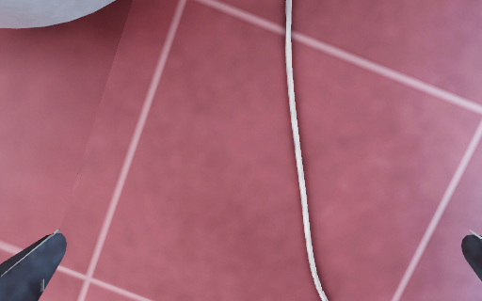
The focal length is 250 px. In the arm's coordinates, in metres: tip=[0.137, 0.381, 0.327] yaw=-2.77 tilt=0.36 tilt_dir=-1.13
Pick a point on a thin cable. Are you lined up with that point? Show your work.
Thin cable: at (313, 270)
Spot straight below the gripper: (250, 143)
Offset right in the picture ≈ 0.083 m
Offset up in the picture ≈ -0.167 m
Picture right, in the arm's axes = (cos(yaw), sin(yaw)) = (cos(-2.77), sin(-2.77)) = (-0.932, -0.363)
Picture up, in the arm's axes = (-sin(yaw), cos(yaw)) = (0.363, -0.932)
Move = offset right × picture right + offset up × picture up = 0.083 × (-0.932, -0.363) + (-0.167) × (0.363, -0.932) = (-0.138, 0.126) m
Goal = tip + move = (0.137, 0.381) + (-0.138, 0.126) = (-0.001, 0.507) m
Distance to move = √((-0.138)² + 0.126²) = 0.187 m
Lined up (within 0.02 m)? 0.187 ≥ 0.02, so no
